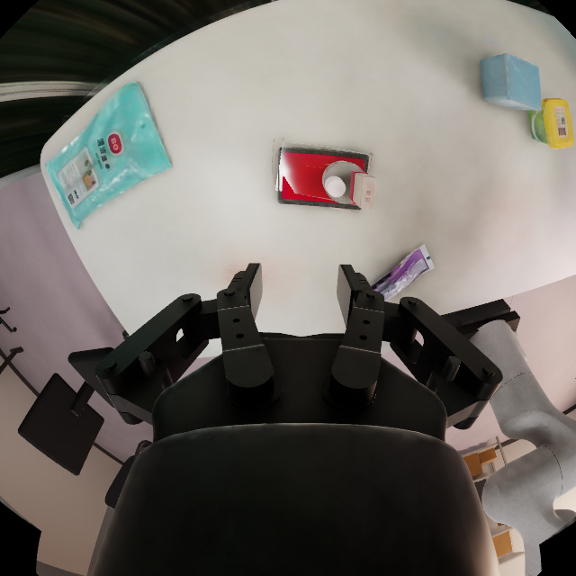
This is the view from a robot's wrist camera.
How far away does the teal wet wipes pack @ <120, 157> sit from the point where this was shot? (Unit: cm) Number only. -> 31.5
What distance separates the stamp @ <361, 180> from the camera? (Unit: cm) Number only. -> 24.2
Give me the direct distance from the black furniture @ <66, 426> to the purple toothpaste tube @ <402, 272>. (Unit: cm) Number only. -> 157.5
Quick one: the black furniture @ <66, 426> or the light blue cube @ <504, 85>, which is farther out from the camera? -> black furniture
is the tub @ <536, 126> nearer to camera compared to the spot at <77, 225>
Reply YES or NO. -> YES.
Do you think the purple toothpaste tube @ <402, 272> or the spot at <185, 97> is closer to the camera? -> spot at <185, 97>
